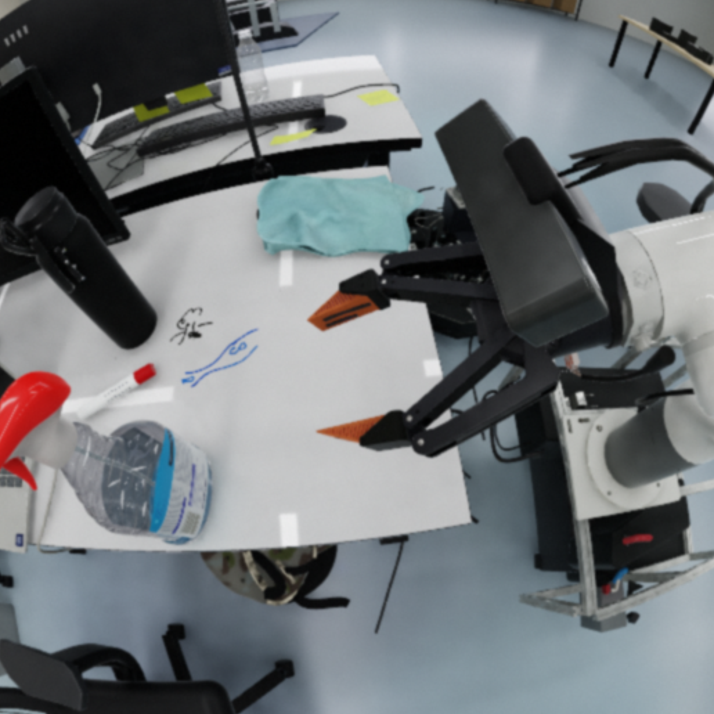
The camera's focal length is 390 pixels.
Question: Which object lies further away from the lens, the white marker pen seen at (115, 392) or the spray bottle seen at (162, 500)?
Answer: The white marker pen.

Question: Which is the more faraway one, pixel (370, 184) or pixel (302, 89)?
Answer: Pixel (302, 89).

Question: quick check: pixel (472, 532) or pixel (10, 202) closer to cam?
Answer: Pixel (10, 202).

Question: how far between pixel (302, 89) and the spray bottle seen at (162, 500)
(in m)
Answer: Roughly 1.01 metres.

Question: Distance from pixel (370, 184) to the white marker pen seen at (115, 392)? (in m)
Answer: Roughly 0.50 metres.

Question: Distance to pixel (353, 675) exceeds distance to pixel (566, 422) by how much? (in m)
Answer: Roughly 0.25 metres.

Question: Pixel (422, 377) closer than 0.3 metres to the lens?
Answer: No.

